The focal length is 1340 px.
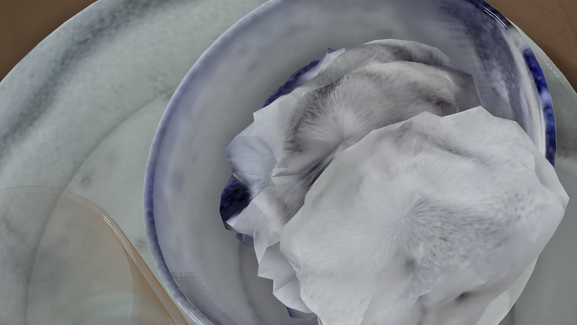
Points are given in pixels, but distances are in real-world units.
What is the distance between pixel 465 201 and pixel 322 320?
4.4cm

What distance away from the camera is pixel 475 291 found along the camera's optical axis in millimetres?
318

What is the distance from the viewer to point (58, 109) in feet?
1.496

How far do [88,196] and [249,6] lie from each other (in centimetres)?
8.4

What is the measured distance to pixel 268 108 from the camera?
36.6 centimetres

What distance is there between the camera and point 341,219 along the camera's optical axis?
32.1cm

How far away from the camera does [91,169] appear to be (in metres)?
0.456

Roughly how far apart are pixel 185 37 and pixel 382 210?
6.33 inches

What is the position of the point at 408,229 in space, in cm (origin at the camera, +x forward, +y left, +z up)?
(31.4, -2.8, -1.6)

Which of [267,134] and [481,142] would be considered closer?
[481,142]

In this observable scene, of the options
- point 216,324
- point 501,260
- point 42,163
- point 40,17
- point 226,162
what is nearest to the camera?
point 501,260

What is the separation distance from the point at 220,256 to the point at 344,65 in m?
0.075

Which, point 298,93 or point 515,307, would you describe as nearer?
point 298,93

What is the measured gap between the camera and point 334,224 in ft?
1.054

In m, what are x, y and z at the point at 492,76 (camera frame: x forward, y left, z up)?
(0.385, -0.058, 0.025)

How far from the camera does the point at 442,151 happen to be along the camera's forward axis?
32.1 cm

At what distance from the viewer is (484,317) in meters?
0.338
